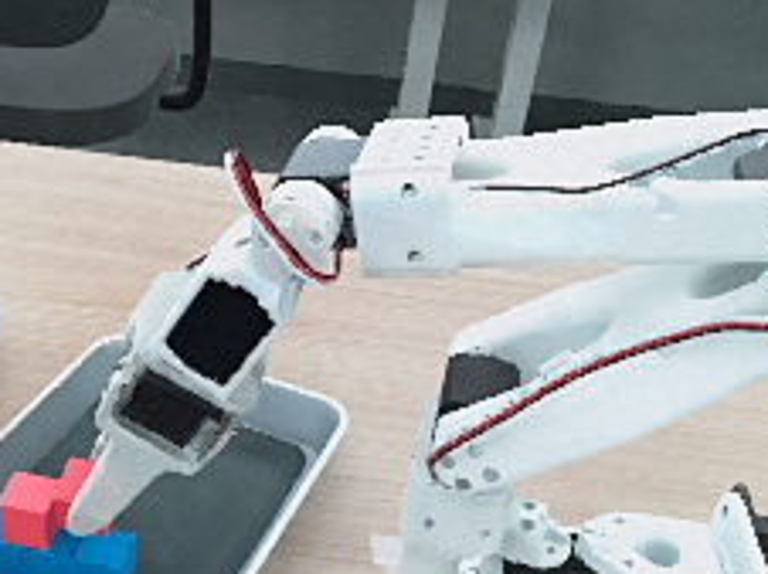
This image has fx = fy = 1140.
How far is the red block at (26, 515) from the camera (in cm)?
44.3
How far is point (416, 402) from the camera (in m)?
0.592
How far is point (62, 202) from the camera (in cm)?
75.2
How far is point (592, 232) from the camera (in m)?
0.314
